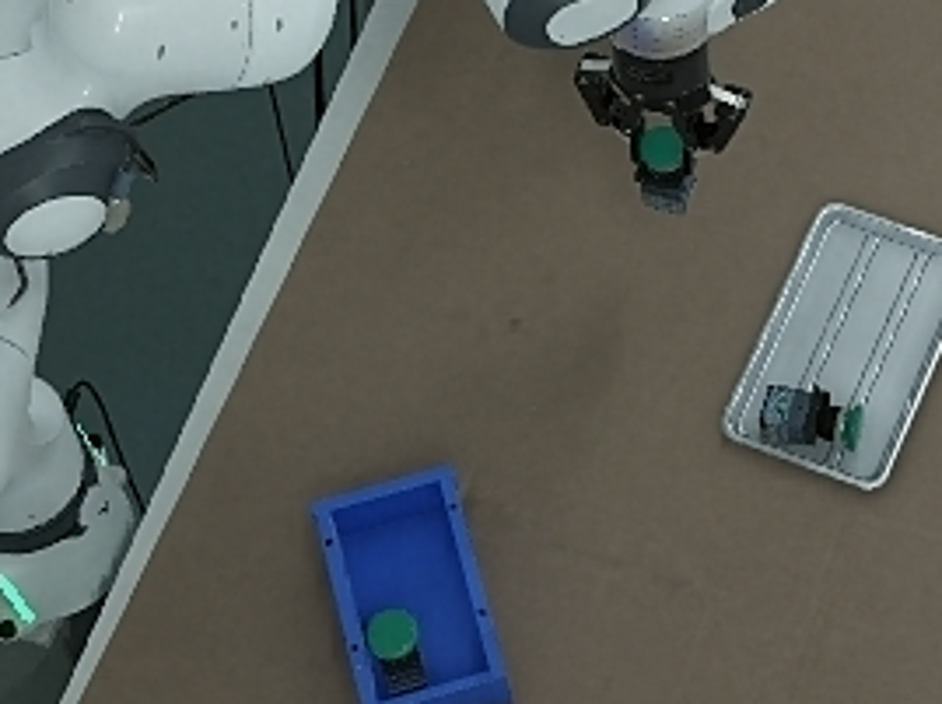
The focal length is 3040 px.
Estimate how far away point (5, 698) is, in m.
2.77
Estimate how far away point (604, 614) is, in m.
2.39
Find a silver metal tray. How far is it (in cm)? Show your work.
Position in the image: (898, 299)
Edge pixels: (774, 311), (931, 379)
Span in the image = sqrt((931 - 774)^2 + (379 - 311)^2) = 171 px
Physical span ≈ 14.2 cm
Distance from the camera = focal length * physical span / span in the image = 3040 * 14.2 / 171 = 252.4 cm
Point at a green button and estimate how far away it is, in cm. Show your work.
Position in the image: (800, 411)
Edge pixels: (760, 409), (864, 422)
Span in the image = sqrt((864 - 760)^2 + (422 - 409)^2) = 105 px
Physical span ≈ 8.5 cm
Distance from the camera = focal length * physical span / span in the image = 3040 * 8.5 / 105 = 246.1 cm
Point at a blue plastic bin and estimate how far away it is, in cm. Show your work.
Position in the image: (411, 537)
Edge pixels: (342, 623), (482, 586)
Span in the image = sqrt((482 - 342)^2 + (623 - 586)^2) = 145 px
Physical span ≈ 11.0 cm
Distance from the camera = focal length * physical span / span in the image = 3040 * 11.0 / 145 = 230.6 cm
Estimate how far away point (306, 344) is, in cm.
253.1
